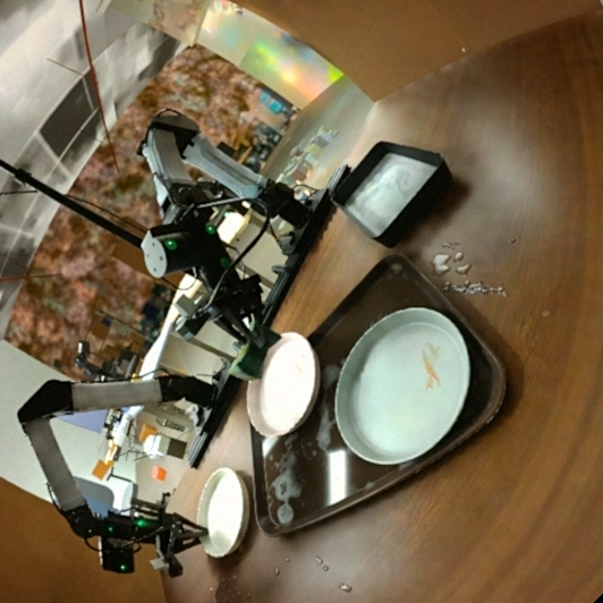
- range to the surface at (470, 88): 45.9 cm
- camera range gap the surface at (450, 217) over the pale blue-green plate seen at (405, 383): 6.3 cm
- distant one of the surface at (577, 193), the surface at (348, 28): The surface at (348, 28)
- which nearer the surface at (399, 125) vs the surface at (56, 483): The surface at (56, 483)
- point-to-point distance the pale blue-green plate seen at (405, 383)–the surface at (470, 88): 61.4 cm
- depth at the surface at (389, 285): 43.8 cm
